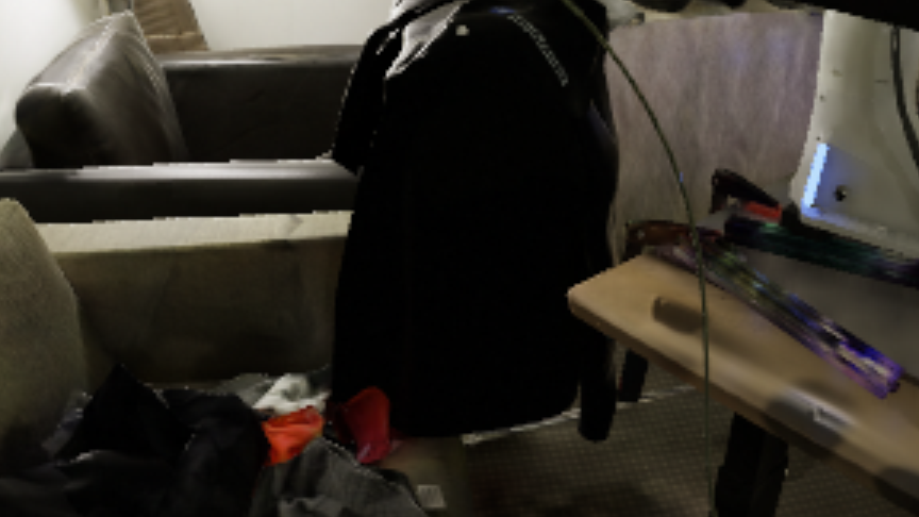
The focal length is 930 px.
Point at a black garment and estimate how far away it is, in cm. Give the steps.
Position in the image: (502, 256)
Edge pixels: (354, 201), (615, 201)
Apparent size = 615 − 354 = 261 px
Actual size ≈ 34.4 cm
Depth = focal length × actual size / apparent size = 930 × 34.4 / 261 = 122.6 cm
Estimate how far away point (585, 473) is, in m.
1.857
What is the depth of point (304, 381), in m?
1.288
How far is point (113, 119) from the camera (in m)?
1.826
